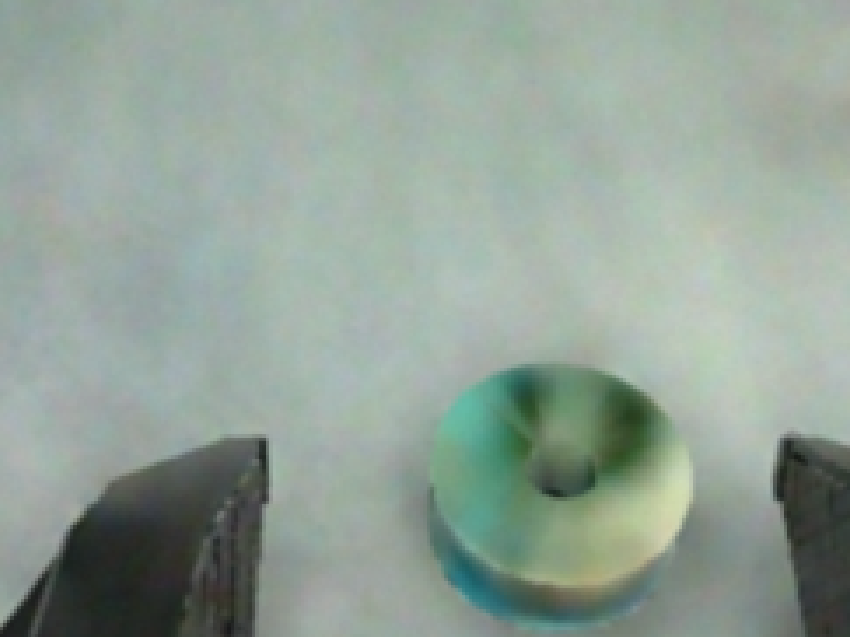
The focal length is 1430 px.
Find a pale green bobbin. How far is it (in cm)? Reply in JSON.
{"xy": [508, 519], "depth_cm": 10.9}
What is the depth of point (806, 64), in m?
0.158
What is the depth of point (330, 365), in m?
0.127
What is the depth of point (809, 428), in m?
0.126
